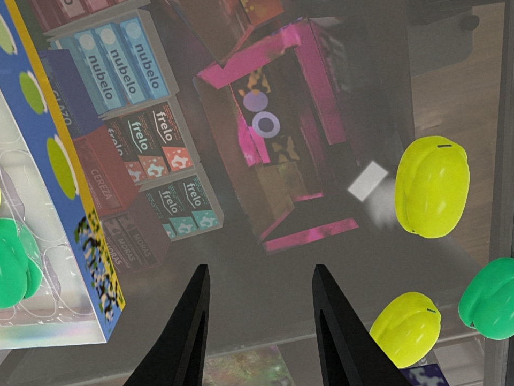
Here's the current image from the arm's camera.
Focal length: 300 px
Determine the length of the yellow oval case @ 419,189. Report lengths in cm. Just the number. 5.4
